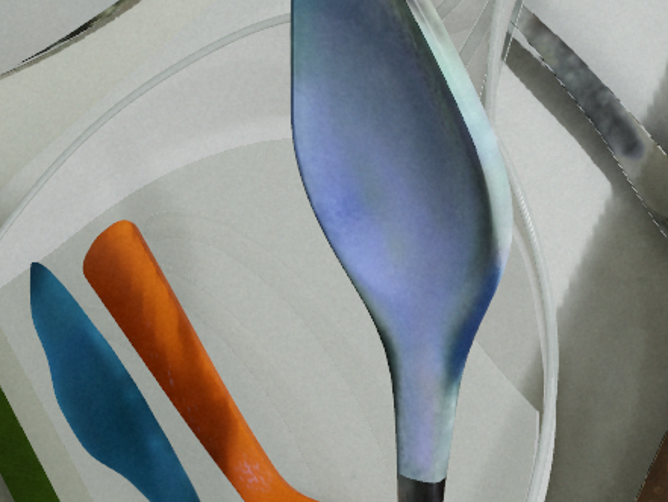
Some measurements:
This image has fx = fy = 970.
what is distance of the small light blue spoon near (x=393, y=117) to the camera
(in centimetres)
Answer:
about 9.1 cm
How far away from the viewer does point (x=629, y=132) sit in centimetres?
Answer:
about 22.9 cm
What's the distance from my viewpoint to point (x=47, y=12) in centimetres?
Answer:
about 28.3 cm
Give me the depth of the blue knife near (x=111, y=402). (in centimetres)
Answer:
about 29.6 cm
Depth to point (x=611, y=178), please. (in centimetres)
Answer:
about 24.0 cm
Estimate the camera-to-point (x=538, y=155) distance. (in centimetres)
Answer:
about 25.0 cm
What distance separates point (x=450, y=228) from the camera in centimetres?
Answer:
about 9.3 cm
